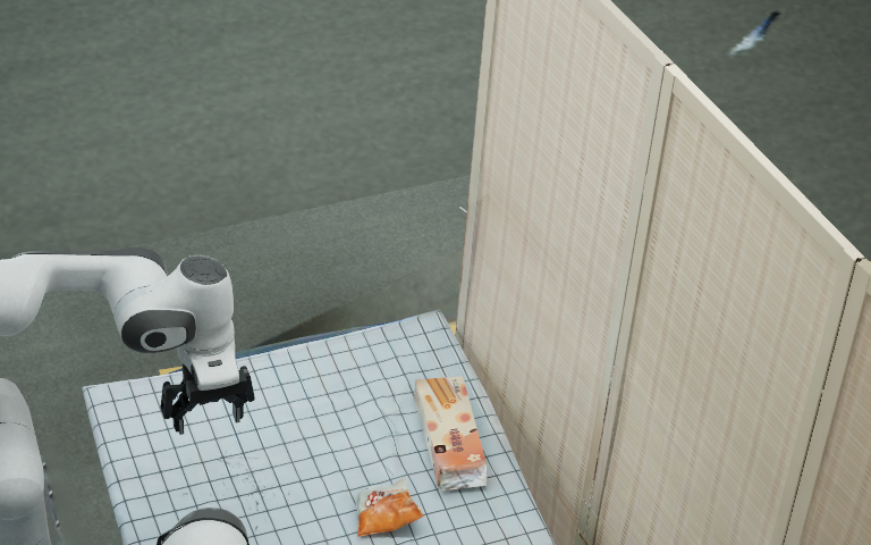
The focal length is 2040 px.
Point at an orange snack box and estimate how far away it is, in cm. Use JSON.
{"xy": [457, 426], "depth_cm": 364.5}
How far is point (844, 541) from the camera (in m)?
2.929
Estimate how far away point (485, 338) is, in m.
3.828
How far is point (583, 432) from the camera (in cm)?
359.3
